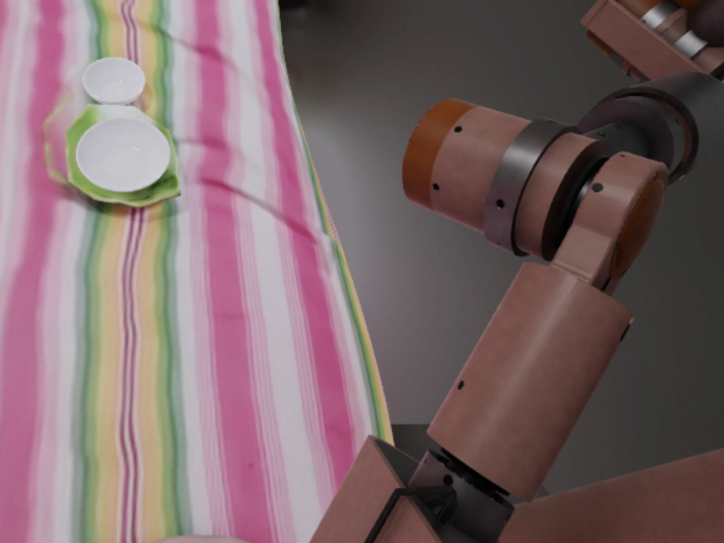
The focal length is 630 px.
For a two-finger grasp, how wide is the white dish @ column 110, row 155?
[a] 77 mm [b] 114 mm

[a] 77 mm

